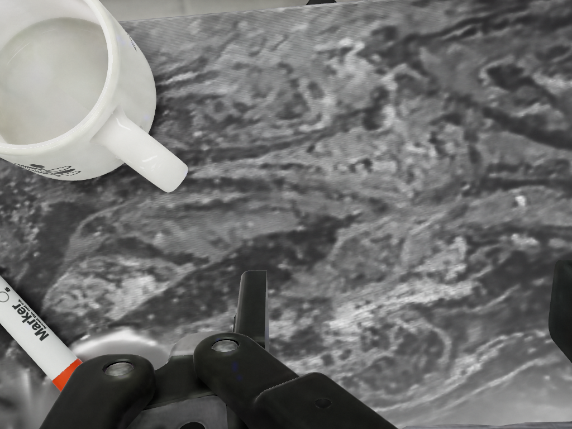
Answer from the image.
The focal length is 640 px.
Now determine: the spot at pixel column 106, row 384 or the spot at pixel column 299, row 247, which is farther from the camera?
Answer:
The spot at pixel column 299, row 247.
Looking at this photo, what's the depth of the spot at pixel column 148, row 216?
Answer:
~39.8 cm.
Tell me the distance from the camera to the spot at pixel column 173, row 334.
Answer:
~39.9 cm.
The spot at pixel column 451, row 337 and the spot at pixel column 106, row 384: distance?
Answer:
~34.1 cm.
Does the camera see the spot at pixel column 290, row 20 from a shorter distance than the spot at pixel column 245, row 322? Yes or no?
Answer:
No.
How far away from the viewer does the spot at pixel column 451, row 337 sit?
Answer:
~41.4 cm.
